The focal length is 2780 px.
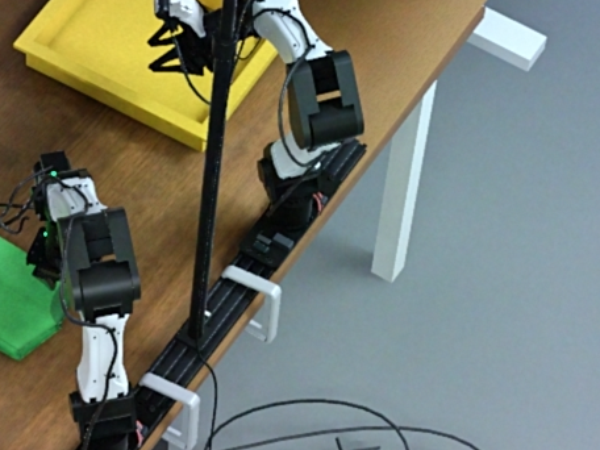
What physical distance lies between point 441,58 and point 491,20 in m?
1.000

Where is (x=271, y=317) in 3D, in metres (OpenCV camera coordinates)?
(-0.043, 0.140, 4.191)

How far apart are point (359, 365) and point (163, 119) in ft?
2.901

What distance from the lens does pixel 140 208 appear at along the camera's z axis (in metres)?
4.275

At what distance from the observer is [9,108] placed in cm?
437.0

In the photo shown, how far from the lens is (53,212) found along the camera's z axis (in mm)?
3850

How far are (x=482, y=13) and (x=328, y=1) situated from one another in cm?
25.4

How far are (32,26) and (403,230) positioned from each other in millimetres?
927

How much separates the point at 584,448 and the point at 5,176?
1.256 metres

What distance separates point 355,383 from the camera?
196.67 inches

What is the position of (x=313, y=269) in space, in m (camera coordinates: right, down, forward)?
(0.026, 0.081, 5.135)

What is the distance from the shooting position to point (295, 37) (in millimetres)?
3931

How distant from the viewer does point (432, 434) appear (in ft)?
16.219

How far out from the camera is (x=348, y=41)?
4.498 meters

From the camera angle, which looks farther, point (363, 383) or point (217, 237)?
point (363, 383)

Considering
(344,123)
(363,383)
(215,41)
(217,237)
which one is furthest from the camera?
(363,383)

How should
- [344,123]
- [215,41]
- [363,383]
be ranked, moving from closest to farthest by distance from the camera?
1. [215,41]
2. [344,123]
3. [363,383]

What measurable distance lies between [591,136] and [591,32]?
0.858 feet

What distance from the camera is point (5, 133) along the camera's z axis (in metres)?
4.340

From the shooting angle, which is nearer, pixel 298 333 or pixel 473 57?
pixel 298 333

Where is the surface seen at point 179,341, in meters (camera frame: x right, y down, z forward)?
(-0.178, 0.172, 4.110)

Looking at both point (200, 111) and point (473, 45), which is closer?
point (200, 111)

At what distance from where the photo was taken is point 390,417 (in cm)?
495.8
